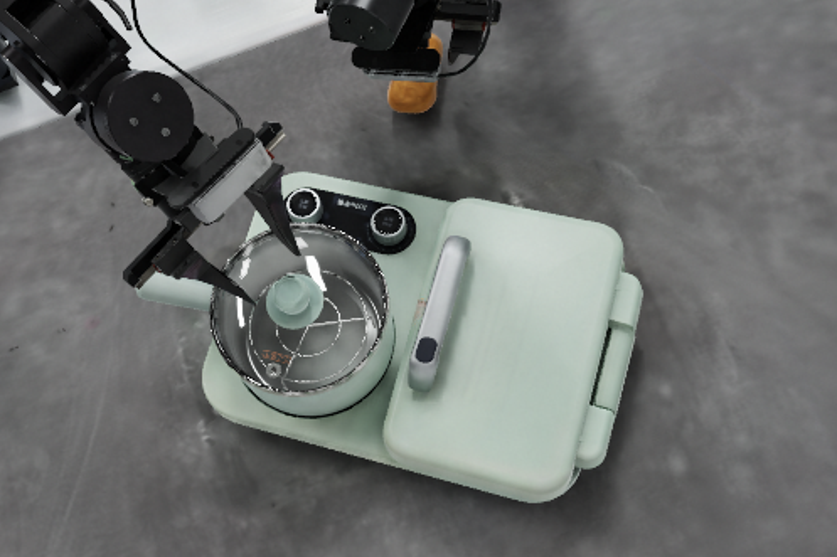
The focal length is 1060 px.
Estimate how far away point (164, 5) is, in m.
1.21
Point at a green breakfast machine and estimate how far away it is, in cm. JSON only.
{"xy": [460, 372], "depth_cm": 93.6}
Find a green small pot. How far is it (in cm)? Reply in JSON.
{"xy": [349, 392], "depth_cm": 93.7}
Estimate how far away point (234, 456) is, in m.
1.04
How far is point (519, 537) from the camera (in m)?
0.97
